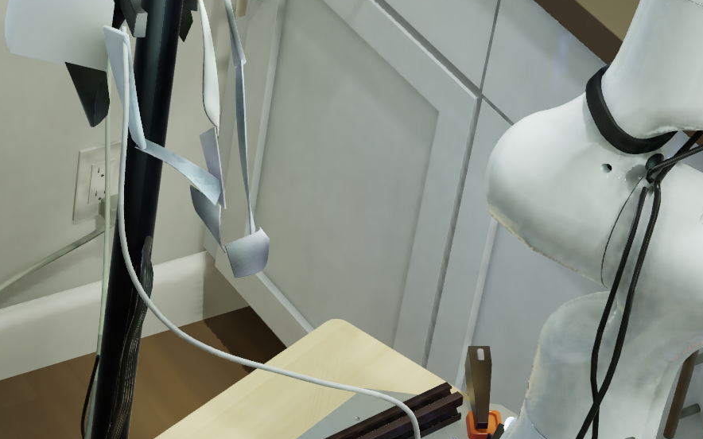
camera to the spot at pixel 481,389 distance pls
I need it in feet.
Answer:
Looks like 7.9 feet.
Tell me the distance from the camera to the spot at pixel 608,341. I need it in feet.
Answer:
That's 6.7 feet.
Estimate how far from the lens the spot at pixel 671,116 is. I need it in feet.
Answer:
I'd estimate 6.4 feet.
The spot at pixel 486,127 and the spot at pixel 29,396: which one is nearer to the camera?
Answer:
Closer: the spot at pixel 486,127
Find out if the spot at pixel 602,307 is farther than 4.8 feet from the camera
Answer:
yes
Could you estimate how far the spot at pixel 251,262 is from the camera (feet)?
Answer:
6.6 feet.
